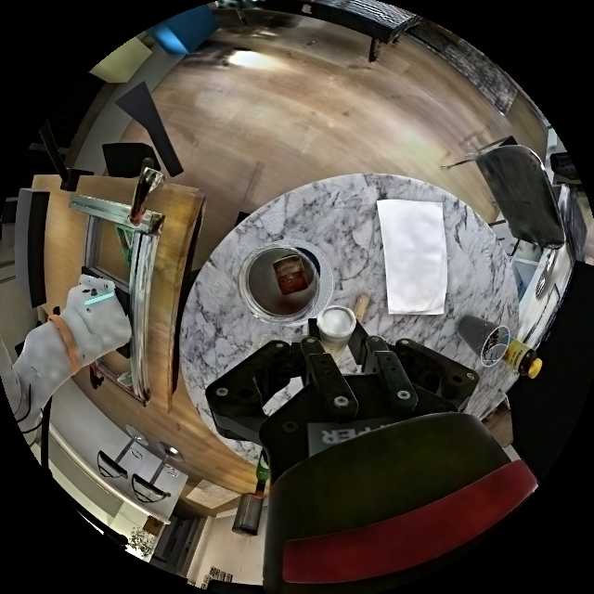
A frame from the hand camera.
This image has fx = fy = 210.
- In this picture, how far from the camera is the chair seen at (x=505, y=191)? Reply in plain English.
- That's 18.0 inches.
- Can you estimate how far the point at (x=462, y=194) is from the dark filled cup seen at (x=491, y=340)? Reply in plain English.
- ~45.4 inches
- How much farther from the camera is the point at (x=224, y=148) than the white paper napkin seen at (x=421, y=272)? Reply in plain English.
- The point at (x=224, y=148) sits 23.6 inches further back.
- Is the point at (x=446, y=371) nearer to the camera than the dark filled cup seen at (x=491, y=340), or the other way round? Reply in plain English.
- Looks like the point at (x=446, y=371).
